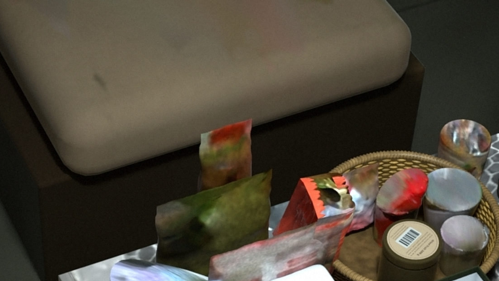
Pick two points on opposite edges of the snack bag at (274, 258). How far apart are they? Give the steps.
True size ~ 18.7 cm
Opposite edges: (208, 279), (322, 243)
Apparent size = sqrt((322 - 208)**2 + (279 - 243)**2) = 120 px
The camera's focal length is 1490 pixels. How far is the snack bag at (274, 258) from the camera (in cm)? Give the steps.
Distance from the camera = focal length * true size / apparent size = 1490 * 18.7 / 120 = 232.2 cm
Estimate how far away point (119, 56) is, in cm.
272.8
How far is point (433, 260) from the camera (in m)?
2.279
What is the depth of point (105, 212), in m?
2.831
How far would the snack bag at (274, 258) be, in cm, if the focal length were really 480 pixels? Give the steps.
Distance from the camera = focal length * true size / apparent size = 480 * 18.7 / 120 = 74.8 cm
